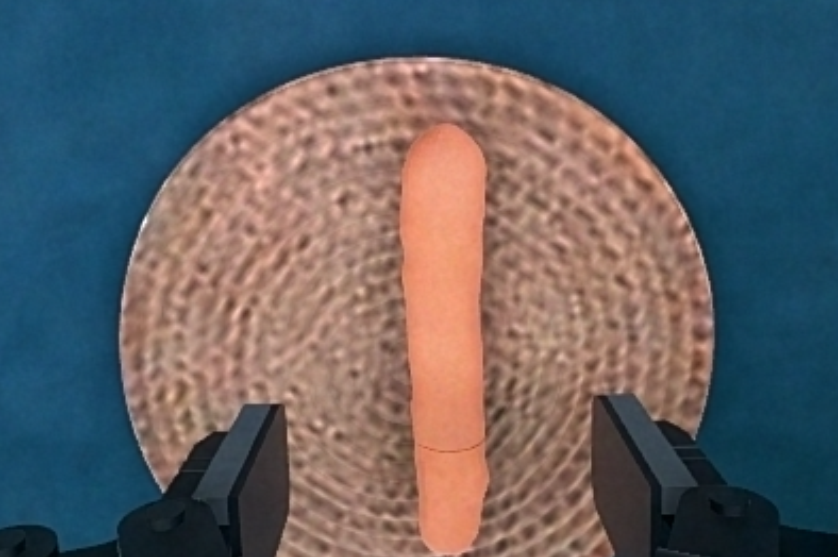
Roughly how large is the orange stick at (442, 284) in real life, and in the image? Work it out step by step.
Real size ≈ 8.2 cm
Edges: (441, 450), (444, 123)
Size in pixels = √((444 − 441)² + (450 − 123)²) = 327 px
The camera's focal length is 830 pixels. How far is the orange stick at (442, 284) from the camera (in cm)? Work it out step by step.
Depth = focal length × real size ÷ size in pixels = 830 × 8.2 ÷ 327 = 20.8 cm
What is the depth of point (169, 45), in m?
0.22
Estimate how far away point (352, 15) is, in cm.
21.5
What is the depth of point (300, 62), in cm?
21.7
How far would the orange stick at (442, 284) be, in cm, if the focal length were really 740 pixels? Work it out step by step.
Depth = focal length × real size ÷ size in pixels = 740 × 8.2 ÷ 327 = 18.6 cm
